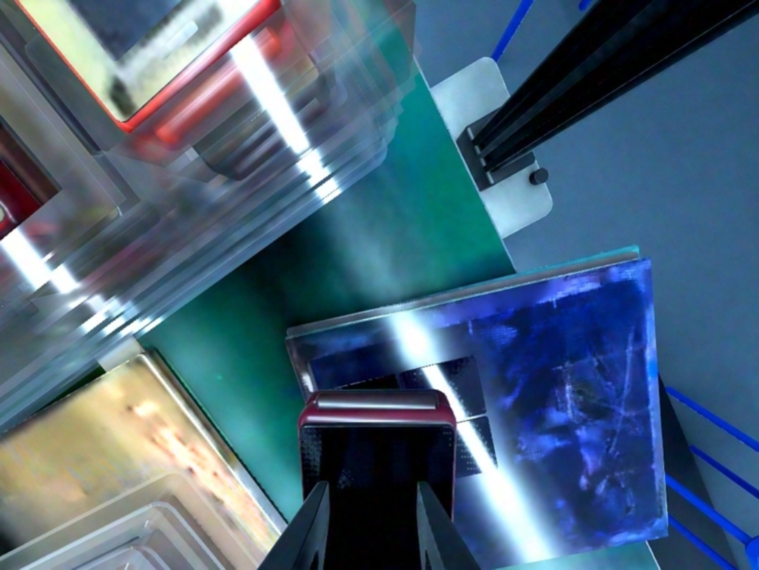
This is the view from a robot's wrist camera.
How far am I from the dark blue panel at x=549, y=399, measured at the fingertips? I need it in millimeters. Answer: Something like 173 millimetres.
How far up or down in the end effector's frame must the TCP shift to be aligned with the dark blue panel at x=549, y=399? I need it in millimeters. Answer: Shift 37 millimetres down.
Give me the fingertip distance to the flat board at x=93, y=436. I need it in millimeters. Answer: Something like 258 millimetres.
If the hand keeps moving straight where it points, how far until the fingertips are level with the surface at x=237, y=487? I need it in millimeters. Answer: Something like 106 millimetres.
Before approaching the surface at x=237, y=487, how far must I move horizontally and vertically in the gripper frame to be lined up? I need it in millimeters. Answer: It's 115 millimetres left and 118 millimetres down.
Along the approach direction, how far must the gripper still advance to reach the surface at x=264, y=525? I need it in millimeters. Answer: It's 105 millimetres.
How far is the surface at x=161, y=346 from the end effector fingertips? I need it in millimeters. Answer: Distance is 209 millimetres.
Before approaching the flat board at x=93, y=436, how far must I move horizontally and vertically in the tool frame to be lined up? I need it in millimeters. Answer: It's 225 millimetres left and 70 millimetres down.
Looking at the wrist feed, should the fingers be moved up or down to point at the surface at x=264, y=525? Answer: I'd say down.
